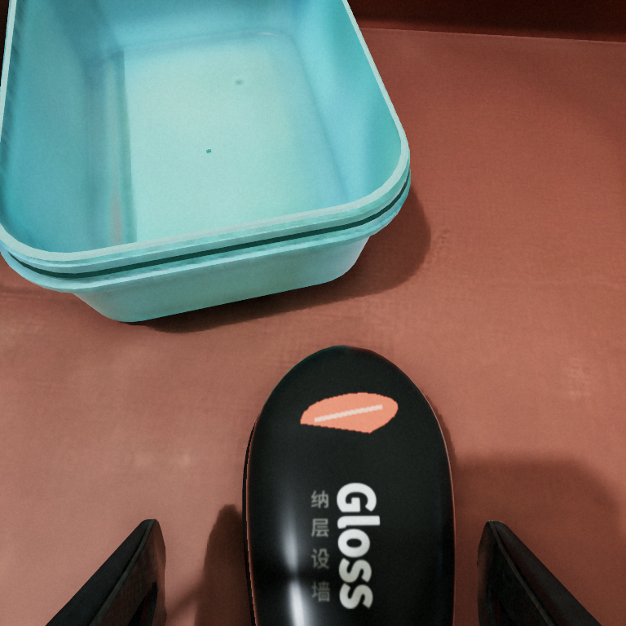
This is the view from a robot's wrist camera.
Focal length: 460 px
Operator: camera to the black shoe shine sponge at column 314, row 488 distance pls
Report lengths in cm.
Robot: 10.7 cm
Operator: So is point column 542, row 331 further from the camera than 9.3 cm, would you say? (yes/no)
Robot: yes
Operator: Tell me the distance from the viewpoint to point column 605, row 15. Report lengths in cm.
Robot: 22.4 cm
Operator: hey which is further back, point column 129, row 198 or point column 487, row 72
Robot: point column 487, row 72
